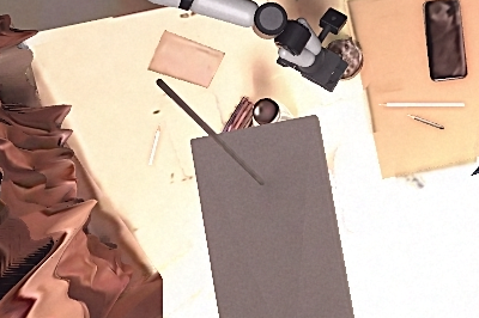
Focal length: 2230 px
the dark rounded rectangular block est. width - 0.08 metres.
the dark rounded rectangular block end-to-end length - 0.17 metres.
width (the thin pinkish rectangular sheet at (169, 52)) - 0.09 metres.
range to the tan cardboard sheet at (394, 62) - 4.59 metres.
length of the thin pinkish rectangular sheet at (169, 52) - 0.14 metres.
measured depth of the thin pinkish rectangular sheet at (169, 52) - 4.66 metres.
